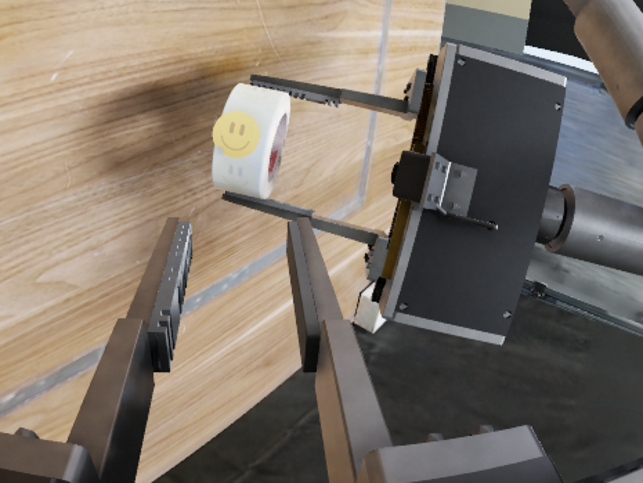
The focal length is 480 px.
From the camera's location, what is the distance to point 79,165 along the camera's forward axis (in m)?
0.29

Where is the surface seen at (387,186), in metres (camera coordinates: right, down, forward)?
(0.108, -0.088, 0.764)

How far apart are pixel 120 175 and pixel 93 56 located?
94 mm

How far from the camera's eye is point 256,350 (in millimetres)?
615

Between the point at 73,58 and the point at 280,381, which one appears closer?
the point at 73,58

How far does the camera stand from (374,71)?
1.918ft

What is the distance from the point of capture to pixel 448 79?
9.83 inches

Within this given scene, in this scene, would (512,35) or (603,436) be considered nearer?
(603,436)

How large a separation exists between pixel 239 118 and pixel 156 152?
0.14 meters

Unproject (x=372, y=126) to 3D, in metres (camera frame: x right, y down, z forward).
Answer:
(0.072, -0.155, 0.638)

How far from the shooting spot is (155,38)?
301 millimetres

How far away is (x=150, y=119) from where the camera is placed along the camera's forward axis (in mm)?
328

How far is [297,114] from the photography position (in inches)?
19.00

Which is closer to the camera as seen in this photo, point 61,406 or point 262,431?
point 61,406

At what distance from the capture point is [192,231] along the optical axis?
42.0 cm

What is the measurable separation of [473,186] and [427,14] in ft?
1.71

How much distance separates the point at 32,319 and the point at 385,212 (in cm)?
59.7
